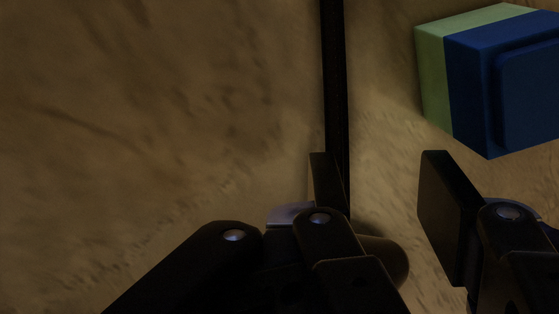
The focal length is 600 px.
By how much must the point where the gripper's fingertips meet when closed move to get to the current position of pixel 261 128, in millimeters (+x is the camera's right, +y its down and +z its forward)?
(-33, -16, 14)

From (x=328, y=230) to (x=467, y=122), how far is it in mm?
70

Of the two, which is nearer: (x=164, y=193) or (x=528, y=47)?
(x=528, y=47)

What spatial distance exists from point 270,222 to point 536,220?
0.185 feet

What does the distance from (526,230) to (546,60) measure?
0.178ft

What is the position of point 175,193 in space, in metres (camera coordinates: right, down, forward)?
(-0.033, 0.011, 0.187)

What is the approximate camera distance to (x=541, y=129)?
0.160 m

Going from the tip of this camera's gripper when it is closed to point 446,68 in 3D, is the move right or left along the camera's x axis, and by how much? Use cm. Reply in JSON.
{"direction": "right", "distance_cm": 2.1}

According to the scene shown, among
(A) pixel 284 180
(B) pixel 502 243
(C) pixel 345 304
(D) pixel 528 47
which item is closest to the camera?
(C) pixel 345 304

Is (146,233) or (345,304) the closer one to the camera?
(345,304)

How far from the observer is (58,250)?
0.603 feet

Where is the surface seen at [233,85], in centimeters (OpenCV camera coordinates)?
(-1.4, -2.2, 17.9)

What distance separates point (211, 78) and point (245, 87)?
1.1 cm

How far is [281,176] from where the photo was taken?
0.194 metres

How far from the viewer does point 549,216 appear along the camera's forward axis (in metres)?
0.230

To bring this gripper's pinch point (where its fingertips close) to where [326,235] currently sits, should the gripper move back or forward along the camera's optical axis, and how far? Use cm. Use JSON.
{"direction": "back", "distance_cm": 5.4}

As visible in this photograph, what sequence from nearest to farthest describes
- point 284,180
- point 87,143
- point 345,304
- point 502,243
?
point 345,304 → point 502,243 → point 87,143 → point 284,180

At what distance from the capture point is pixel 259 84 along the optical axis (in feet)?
0.594

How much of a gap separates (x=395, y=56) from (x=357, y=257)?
101 mm

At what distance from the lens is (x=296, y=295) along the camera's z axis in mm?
127

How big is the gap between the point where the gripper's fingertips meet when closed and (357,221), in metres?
0.038

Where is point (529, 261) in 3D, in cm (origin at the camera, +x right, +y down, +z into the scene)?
(4.3, 1.8, 10.2)

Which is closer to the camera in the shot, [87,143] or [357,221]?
[87,143]

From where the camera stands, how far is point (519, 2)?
19.4 centimetres

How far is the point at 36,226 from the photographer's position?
179 millimetres

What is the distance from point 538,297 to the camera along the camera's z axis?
0.093 metres

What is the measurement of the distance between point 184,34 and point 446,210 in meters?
0.086
